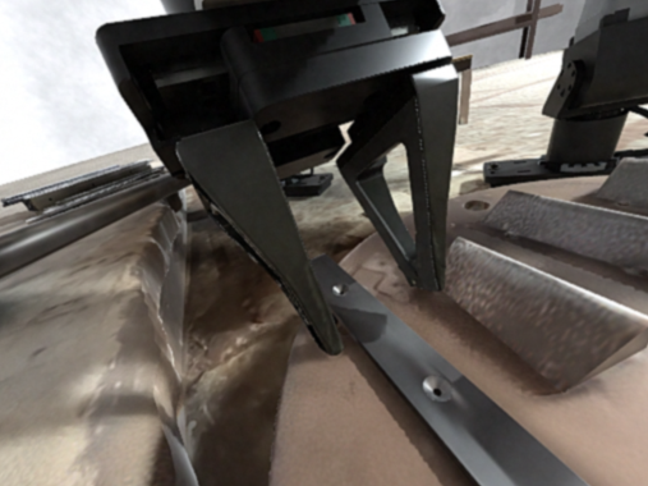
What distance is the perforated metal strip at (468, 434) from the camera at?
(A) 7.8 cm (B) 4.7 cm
(A)
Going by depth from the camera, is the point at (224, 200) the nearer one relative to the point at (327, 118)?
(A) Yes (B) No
(A)
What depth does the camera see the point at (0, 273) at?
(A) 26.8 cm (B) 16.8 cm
(B)
